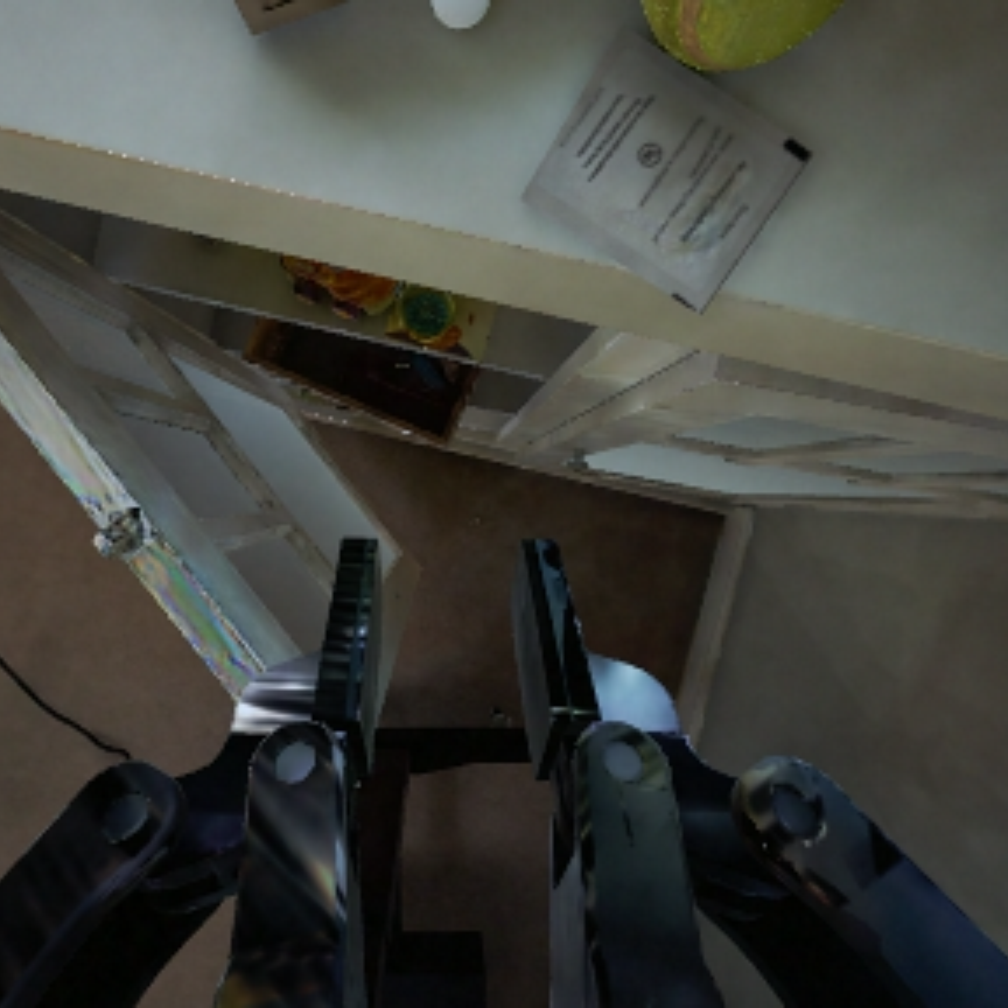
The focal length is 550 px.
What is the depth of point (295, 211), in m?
0.21
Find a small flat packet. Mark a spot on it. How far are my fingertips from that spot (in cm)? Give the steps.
Where the fingertips would meet: at (448, 570), depth ≈ 11.3 cm
Small flat packet: at (701, 208), depth ≈ 18.3 cm
Forward = object depth - fingertip depth = 18.3 - 11.3 = 7.0 cm
Right of the fingertips ≈ 8.7 cm
Down from the fingertips ≈ -11.1 cm
Total distance = sqrt(forward^2 + right^2 + down^2) = sqrt(7.0^2 + 8.7^2 + (-11.1)^2) = 15.7 cm
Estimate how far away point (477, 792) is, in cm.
129.5
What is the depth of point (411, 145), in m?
0.19
